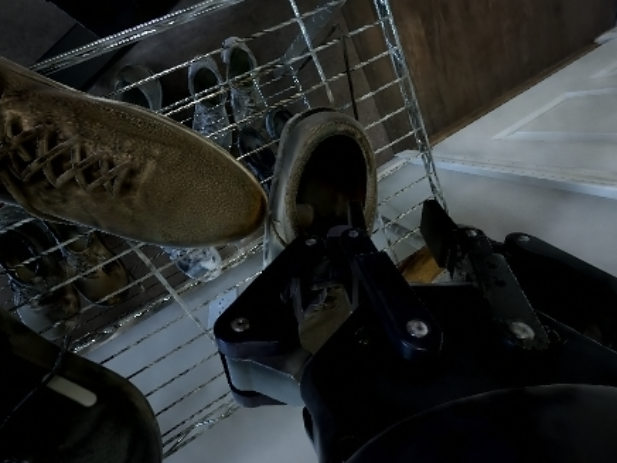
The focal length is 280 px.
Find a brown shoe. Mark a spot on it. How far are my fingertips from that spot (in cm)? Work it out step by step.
Where the fingertips would meet: at (390, 217), depth ≈ 17.1 cm
Brown shoe: at (74, 159), depth ≈ 16.3 cm
Ahead = object depth - fingertip depth = 16.3 - 17.1 = -0.8 cm
Right of the fingertips ≈ -18.3 cm
Down from the fingertips ≈ -3.3 cm
Straight-line distance = √(ahead² + right² + down²) = √((-0.8)² + (-18.3)² + (-3.3)²) = 18.6 cm
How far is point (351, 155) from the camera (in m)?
0.279
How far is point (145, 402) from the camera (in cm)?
30.0
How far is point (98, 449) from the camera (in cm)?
24.7
